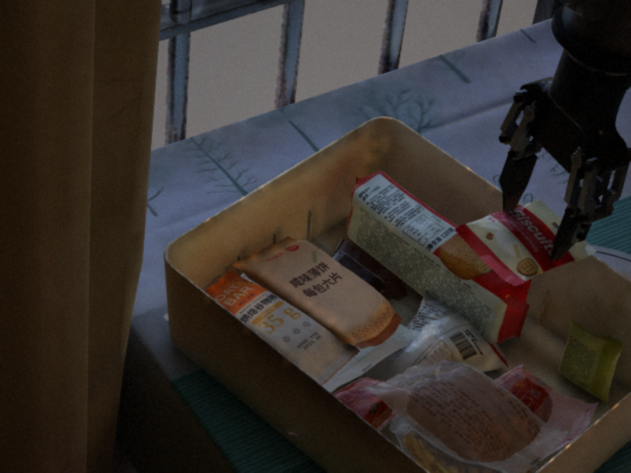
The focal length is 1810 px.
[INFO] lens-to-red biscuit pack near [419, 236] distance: 5 feet
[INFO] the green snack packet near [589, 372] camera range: 4 feet
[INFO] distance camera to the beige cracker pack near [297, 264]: 5 feet
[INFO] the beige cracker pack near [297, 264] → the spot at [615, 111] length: 1 foot
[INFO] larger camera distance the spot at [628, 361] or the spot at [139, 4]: the spot at [628, 361]
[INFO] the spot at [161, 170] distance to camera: 5 feet
